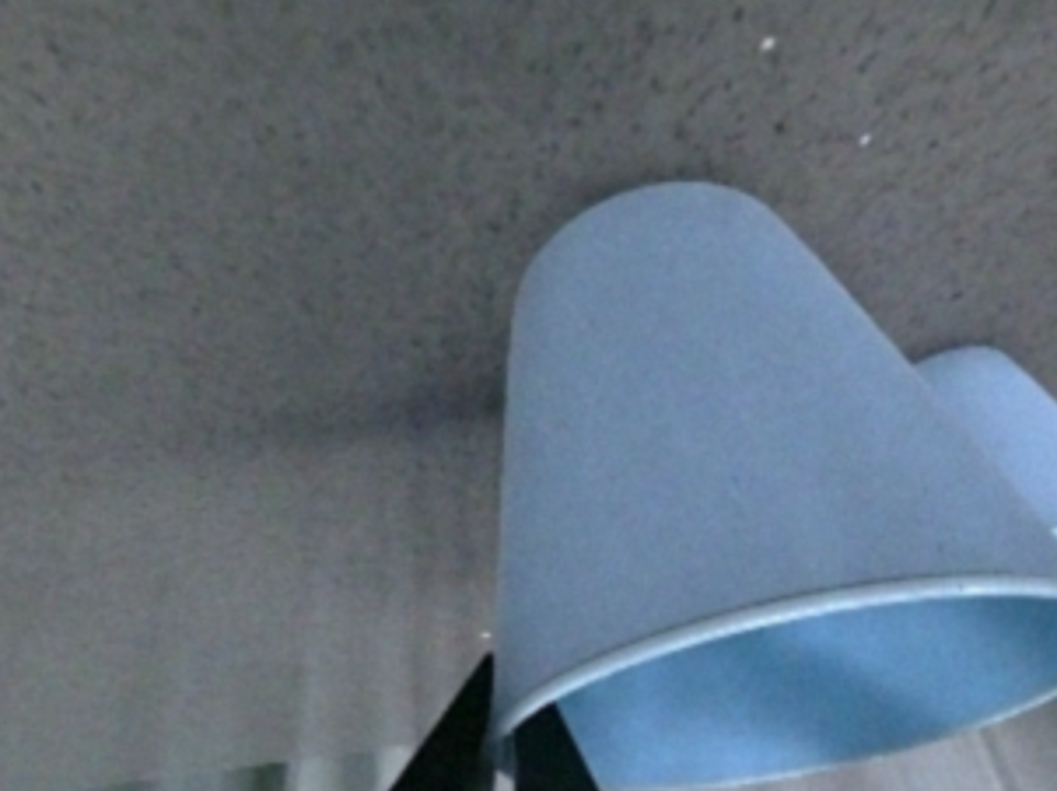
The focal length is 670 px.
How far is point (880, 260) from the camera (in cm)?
22.0
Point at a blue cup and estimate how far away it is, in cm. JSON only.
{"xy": [705, 589], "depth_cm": 6.2}
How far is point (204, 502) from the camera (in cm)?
28.1
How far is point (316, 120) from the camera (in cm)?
16.3
